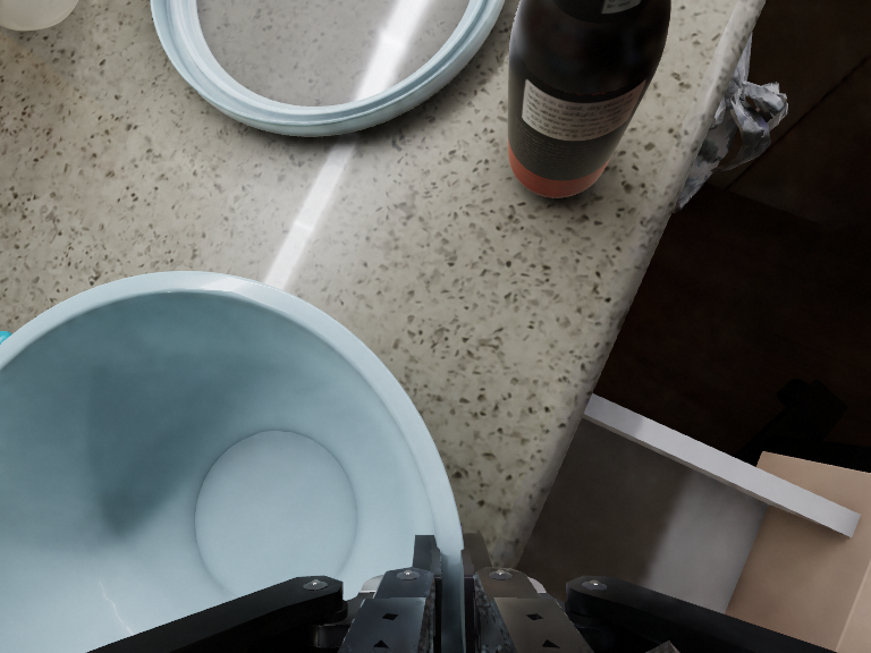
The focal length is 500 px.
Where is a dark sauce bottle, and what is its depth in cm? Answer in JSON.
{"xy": [569, 83], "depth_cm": 14.2}
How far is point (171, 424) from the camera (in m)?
0.219
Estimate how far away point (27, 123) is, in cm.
27.4
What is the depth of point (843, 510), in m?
0.242
